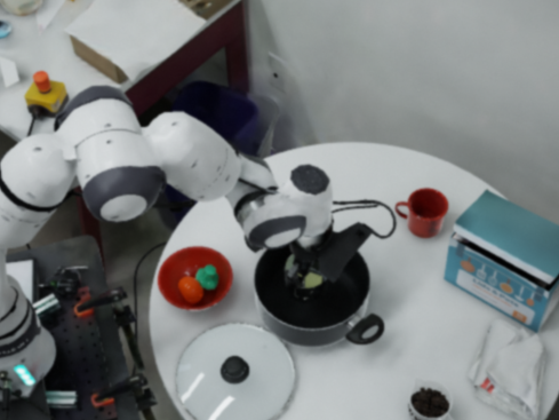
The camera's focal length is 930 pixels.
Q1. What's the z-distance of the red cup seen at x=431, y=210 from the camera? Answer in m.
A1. I'd estimate 2.14 m.

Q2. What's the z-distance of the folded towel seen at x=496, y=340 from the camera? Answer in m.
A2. I'd estimate 1.92 m.

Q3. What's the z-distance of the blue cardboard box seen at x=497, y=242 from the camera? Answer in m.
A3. I'd estimate 1.86 m.

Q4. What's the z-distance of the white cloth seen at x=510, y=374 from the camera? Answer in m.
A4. I'd estimate 1.84 m.

